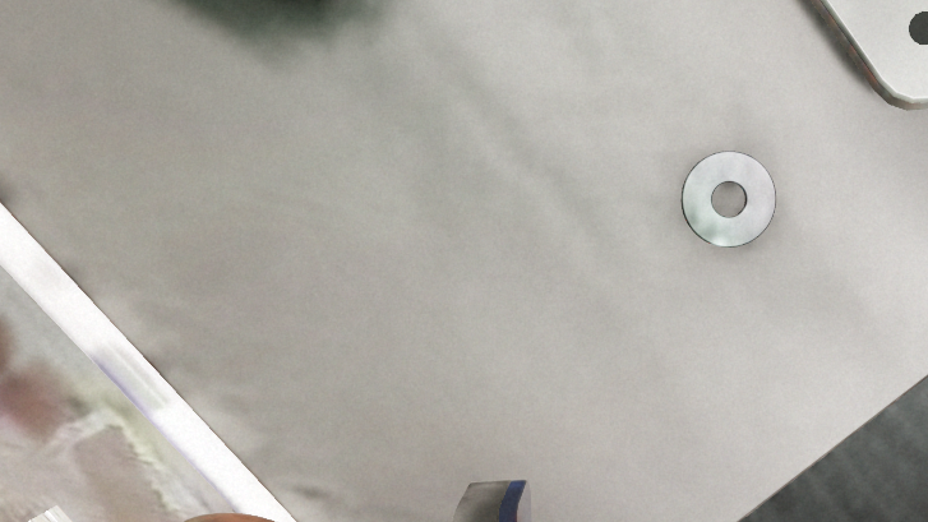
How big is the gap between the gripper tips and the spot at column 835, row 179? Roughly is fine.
4 inches.
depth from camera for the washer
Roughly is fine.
10 inches.
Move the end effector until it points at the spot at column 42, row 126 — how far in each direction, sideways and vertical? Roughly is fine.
6 inches to the left, 1 inch up.
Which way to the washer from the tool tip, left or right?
Left.
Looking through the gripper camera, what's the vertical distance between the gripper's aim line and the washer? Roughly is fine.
1 inch up.
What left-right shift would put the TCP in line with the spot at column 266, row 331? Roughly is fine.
4 inches to the left.
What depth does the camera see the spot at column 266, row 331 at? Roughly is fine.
10 inches.
